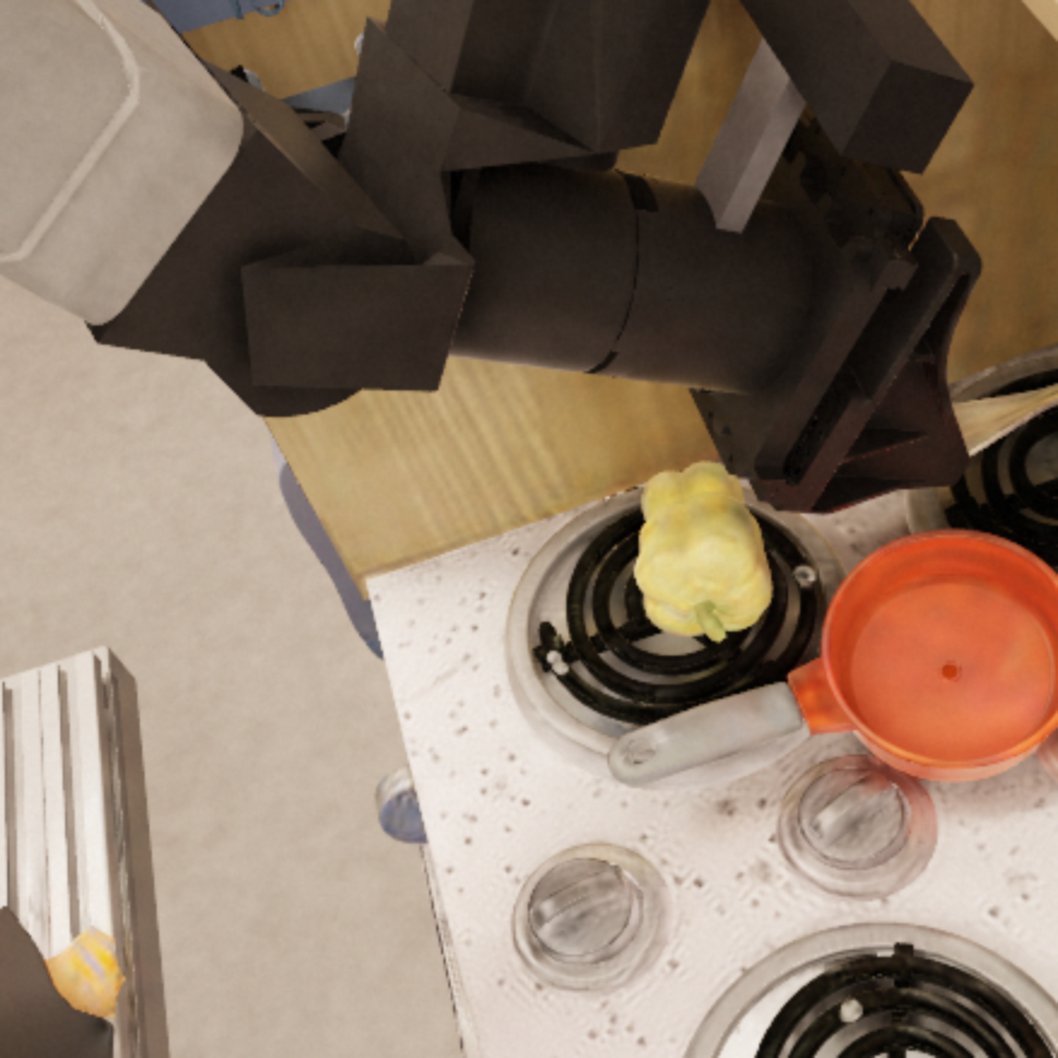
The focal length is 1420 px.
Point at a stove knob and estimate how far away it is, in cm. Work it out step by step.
Position in the image: (560, 912)
Edges: (528, 912), (638, 912)
Span in the image = 638 - 528 = 110 px
Actual span: about 3.6 cm
Distance from the camera = focal length * actual span / span in the image = 1420 * 3.6 / 110 = 46.5 cm
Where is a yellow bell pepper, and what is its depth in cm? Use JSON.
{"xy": [695, 526], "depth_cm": 48.3}
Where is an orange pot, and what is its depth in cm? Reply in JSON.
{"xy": [984, 644], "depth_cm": 50.3}
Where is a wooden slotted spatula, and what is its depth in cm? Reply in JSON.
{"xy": [1013, 413], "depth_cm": 50.7}
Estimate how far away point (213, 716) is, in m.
1.30
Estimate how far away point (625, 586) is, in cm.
53.4
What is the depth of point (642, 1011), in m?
0.46
